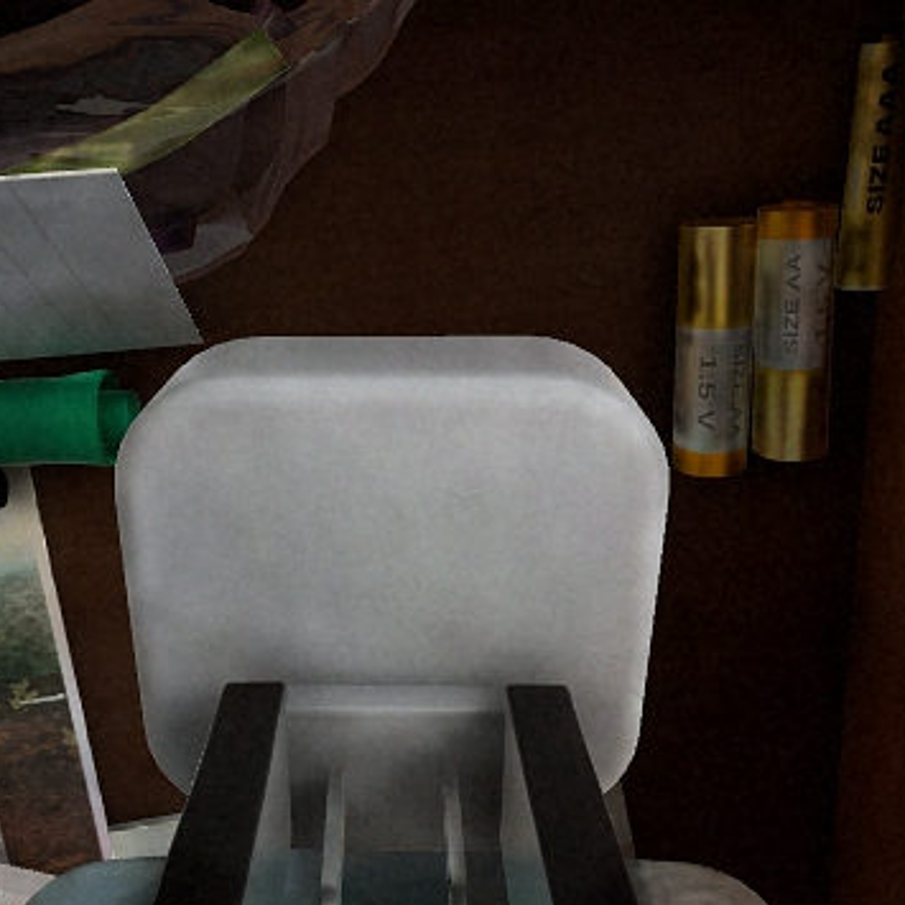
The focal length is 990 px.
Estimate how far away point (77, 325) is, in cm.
17.9
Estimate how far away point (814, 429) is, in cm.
18.9
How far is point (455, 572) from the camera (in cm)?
10.8
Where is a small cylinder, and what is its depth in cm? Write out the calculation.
Position in the image: (799, 427)
Endpoints: (791, 461), (798, 199)
Size in pixels = √((798 − 791)² + (461 − 199)²) = 262 px
Real size ≈ 4.9 cm
Distance from the camera = focal length × real size / size in pixels = 990 × 4.9 / 262 = 18.5 cm
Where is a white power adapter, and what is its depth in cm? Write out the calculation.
Position in the image: (386, 597)
Endpoints: (132, 627), (651, 627)
Size in pixels = 651 − 132 = 519 px
Real size ≈ 5.8 cm
Distance from the camera = focal length × real size / size in pixels = 990 × 5.8 / 519 = 11.1 cm
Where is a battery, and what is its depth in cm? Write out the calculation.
Position in the image: (878, 75)
Endpoints: (864, 290), (893, 33)
Size in pixels = √((893 − 864)² + (290 − 33)²) = 259 px
Real size ≈ 4.4 cm
Distance from the camera = focal length × real size / size in pixels = 990 × 4.4 / 259 = 16.8 cm
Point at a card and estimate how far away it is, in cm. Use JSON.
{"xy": [31, 240], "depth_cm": 14.5}
